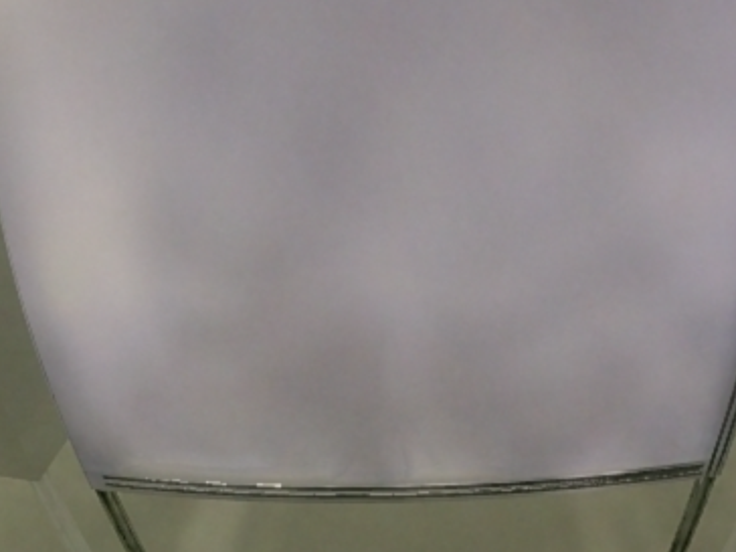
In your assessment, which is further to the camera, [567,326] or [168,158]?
[567,326]

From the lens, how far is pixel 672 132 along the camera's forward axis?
0.649 m

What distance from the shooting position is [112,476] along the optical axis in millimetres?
957

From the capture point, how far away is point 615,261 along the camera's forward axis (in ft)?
2.383

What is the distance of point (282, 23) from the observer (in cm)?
64.4

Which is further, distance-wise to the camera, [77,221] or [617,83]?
[77,221]

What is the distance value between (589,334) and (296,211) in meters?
0.457

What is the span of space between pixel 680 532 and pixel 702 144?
834 mm

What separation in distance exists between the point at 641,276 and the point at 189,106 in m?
0.670

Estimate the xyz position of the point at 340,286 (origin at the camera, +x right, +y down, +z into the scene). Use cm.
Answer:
(-3.8, 1.4, 77.3)

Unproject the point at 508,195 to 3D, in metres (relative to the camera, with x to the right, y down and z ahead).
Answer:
(0.181, -0.107, 0.705)

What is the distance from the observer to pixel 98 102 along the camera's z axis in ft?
2.283

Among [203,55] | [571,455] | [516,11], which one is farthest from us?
[571,455]

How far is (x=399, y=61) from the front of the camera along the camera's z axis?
0.652m

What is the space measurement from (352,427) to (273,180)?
1.318 ft

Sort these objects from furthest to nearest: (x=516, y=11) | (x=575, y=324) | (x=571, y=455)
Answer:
1. (x=571, y=455)
2. (x=575, y=324)
3. (x=516, y=11)

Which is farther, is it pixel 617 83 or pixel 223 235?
pixel 223 235

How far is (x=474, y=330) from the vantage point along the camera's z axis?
2.572 ft

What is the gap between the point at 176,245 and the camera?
2.518 feet

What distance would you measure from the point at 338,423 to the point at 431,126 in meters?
0.475

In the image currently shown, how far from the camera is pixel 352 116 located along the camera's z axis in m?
0.683

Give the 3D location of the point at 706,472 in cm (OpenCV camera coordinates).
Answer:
(63.0, 37.5, 86.8)

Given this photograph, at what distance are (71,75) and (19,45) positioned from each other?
0.373ft
